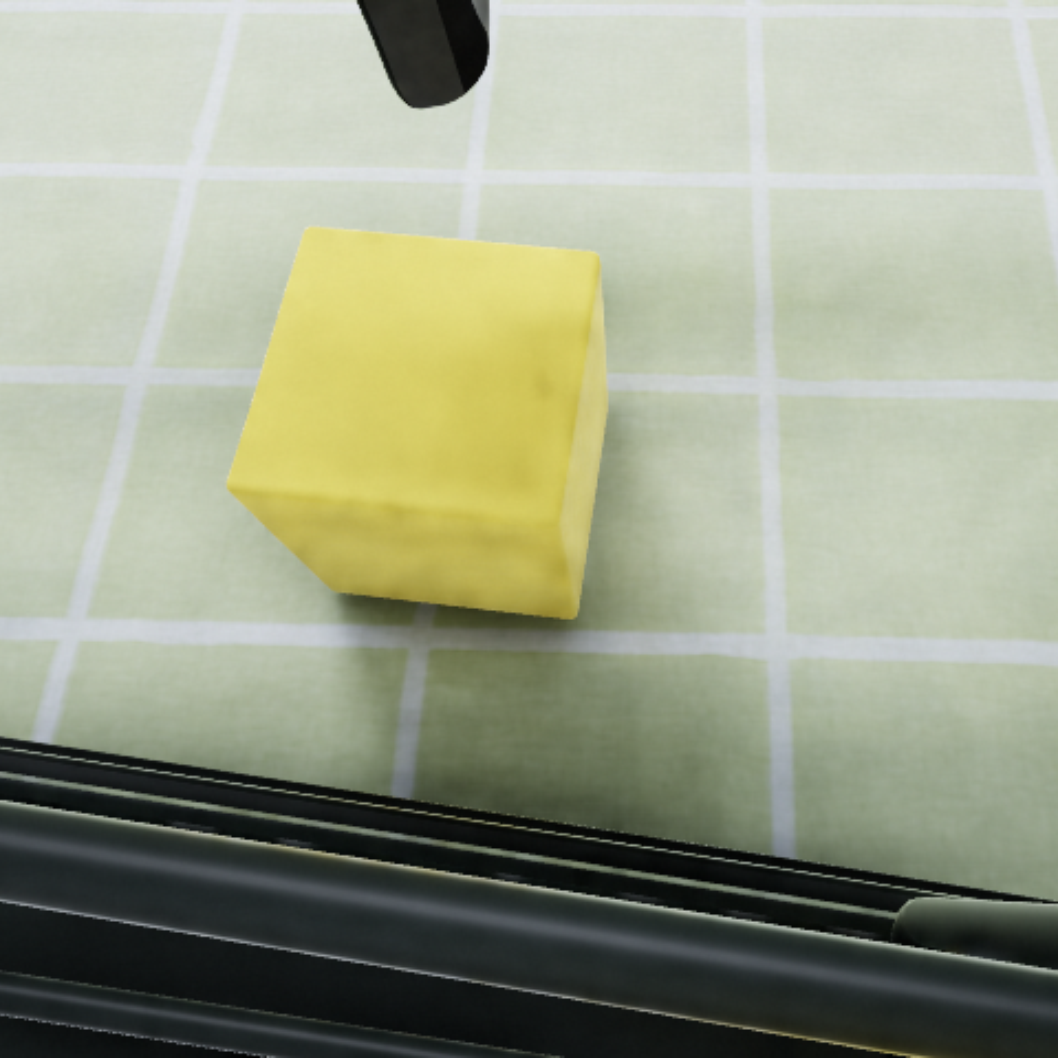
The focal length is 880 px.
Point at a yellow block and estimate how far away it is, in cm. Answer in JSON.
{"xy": [386, 397], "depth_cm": 9.1}
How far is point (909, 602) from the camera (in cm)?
11.9
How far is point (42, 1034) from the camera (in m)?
0.090
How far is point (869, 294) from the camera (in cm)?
13.7
